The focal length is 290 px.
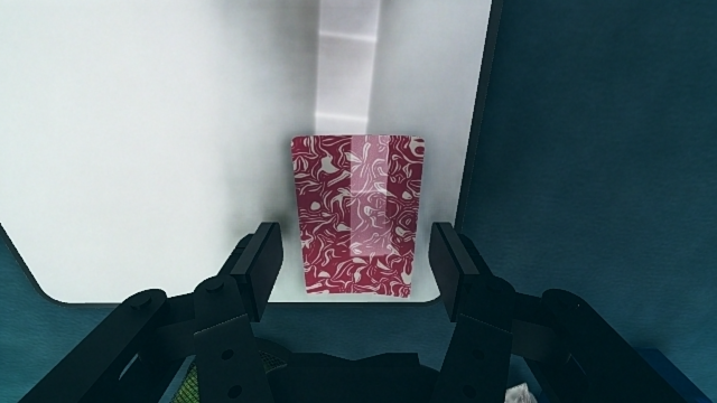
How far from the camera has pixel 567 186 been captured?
5.57 inches

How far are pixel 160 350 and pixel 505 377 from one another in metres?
0.091

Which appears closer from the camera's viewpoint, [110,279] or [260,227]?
[260,227]

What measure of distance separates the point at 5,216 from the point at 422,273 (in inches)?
8.24

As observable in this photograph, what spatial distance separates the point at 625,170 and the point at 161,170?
0.706 ft

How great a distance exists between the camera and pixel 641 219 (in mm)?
150

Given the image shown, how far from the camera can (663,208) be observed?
147 mm

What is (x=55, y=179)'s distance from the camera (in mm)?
133

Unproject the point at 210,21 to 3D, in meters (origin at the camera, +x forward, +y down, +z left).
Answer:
(0.106, -0.065, 0.054)

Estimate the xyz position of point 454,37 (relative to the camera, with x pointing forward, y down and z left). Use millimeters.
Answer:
(109, -61, -36)

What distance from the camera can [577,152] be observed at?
5.27 inches

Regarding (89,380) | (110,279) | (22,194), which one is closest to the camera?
(89,380)

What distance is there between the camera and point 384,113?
121mm

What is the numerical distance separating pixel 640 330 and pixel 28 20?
0.343 m

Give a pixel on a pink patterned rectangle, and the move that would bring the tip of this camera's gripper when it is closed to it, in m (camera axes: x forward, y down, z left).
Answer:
[382,194], offset (0.001, -0.021, -0.012)

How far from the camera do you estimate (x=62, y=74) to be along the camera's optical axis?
11.4 cm

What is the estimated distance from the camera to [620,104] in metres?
0.125

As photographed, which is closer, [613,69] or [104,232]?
[613,69]
